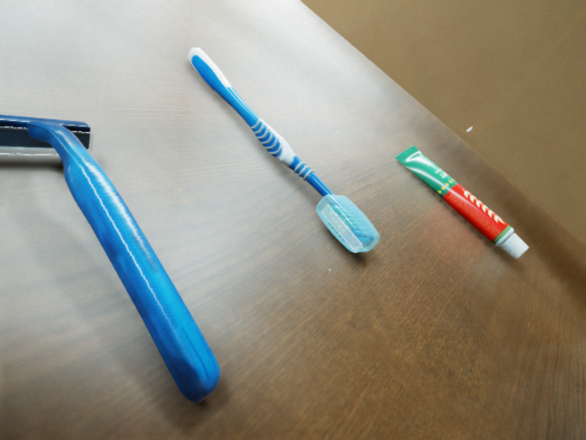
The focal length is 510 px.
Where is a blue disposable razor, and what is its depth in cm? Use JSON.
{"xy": [86, 182], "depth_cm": 16.0}
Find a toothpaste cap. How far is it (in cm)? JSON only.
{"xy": [513, 244], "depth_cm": 44.9}
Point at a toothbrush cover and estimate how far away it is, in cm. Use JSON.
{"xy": [366, 237], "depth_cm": 27.0}
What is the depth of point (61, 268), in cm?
15.4
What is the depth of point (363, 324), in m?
0.23
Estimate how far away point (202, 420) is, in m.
0.14
